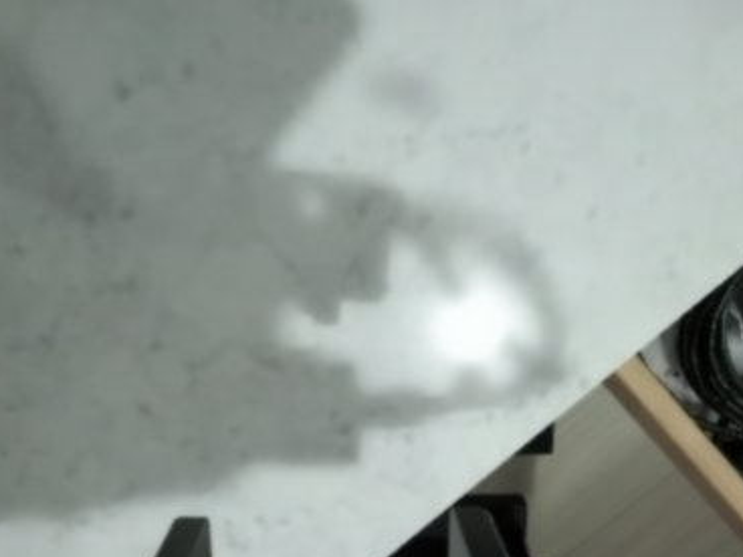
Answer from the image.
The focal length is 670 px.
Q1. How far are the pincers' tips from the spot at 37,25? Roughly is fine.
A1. approximately 0.22 meters

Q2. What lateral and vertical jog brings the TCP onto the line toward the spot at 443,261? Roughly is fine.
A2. right by 0.04 meters / up by 0.05 meters

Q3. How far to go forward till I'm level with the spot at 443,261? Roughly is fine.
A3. approximately 0.13 meters

